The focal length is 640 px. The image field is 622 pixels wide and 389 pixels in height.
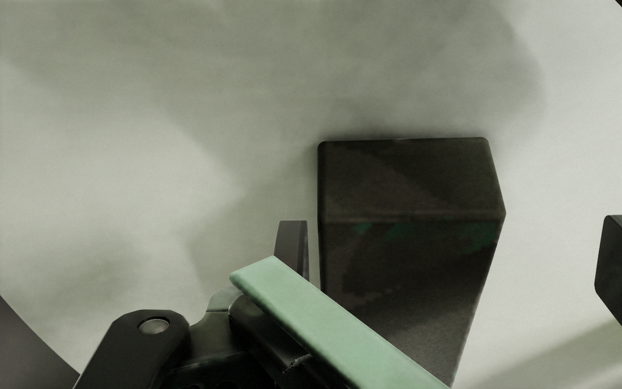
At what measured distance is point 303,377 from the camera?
92mm

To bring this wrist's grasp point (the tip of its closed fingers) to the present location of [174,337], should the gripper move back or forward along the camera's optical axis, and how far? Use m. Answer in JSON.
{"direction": "back", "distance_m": 0.061}

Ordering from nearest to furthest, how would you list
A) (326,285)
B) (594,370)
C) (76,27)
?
1. (76,27)
2. (326,285)
3. (594,370)

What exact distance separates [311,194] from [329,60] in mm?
53

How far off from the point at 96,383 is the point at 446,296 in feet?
0.405

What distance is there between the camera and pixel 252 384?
115mm

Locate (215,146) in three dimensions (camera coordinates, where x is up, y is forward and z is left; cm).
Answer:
(1.4, 19.0, 2.8)

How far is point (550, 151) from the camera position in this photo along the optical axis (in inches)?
7.54

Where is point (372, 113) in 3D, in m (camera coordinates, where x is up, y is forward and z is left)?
(0.023, 0.180, -0.017)

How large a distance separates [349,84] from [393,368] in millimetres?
101

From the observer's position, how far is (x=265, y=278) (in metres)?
0.110

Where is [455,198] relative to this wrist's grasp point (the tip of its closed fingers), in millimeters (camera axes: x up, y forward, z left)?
(11, 0, -2)

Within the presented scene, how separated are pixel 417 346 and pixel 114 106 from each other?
0.127m

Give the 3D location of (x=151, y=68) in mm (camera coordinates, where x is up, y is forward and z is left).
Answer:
(33, 168, 42)

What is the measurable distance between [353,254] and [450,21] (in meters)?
0.067

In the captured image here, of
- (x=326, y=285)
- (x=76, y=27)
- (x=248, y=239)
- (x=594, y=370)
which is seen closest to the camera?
(x=76, y=27)

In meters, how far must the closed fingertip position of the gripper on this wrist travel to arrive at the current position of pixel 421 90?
0.041

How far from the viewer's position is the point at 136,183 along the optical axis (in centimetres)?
20.3

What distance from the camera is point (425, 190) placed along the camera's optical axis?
17.2 cm

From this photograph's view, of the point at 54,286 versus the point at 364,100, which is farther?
the point at 54,286

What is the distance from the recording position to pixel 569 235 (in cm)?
22.3

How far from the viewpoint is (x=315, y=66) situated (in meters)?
0.168

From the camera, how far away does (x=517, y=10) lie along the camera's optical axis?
6.10 inches

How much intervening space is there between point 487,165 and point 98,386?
0.391 ft

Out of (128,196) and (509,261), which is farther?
(509,261)

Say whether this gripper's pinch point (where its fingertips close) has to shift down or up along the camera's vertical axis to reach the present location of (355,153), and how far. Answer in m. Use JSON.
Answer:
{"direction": "up", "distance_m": 0.023}

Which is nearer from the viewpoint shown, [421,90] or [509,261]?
[421,90]
